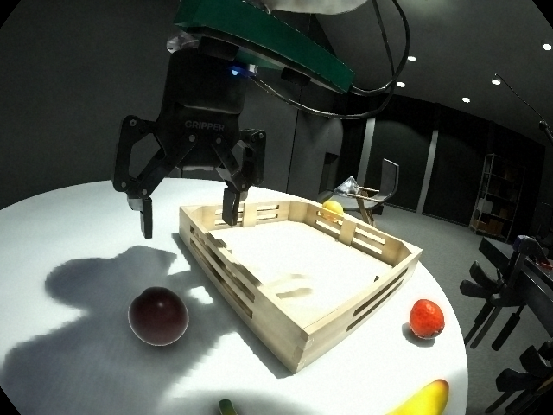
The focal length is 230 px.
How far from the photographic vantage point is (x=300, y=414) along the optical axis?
11.5 centimetres

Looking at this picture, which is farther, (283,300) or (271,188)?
(271,188)

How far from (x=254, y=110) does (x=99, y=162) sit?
1146 millimetres

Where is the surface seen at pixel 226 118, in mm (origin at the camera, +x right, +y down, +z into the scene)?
(-45, -81, 191)

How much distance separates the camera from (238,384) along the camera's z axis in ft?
0.446

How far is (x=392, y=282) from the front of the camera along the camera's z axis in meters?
0.249

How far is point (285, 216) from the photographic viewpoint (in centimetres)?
50.7

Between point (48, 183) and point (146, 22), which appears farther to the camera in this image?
point (146, 22)

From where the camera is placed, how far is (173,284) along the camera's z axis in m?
0.242

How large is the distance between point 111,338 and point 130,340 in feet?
0.063

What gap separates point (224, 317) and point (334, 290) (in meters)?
0.144

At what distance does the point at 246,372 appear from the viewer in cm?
14.9

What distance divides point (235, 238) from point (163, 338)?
0.818ft

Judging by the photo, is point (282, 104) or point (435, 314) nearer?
point (435, 314)

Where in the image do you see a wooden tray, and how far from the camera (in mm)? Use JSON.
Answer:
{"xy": [330, 287], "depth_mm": 278}

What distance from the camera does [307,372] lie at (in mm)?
155

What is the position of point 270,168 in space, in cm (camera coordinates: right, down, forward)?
(-5.8, -35.3, 201.4)

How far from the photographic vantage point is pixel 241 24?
8.4 cm

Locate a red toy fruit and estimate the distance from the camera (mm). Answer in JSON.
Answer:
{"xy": [422, 325], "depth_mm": 182}

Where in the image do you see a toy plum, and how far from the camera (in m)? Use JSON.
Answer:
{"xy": [170, 314], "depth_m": 0.150}
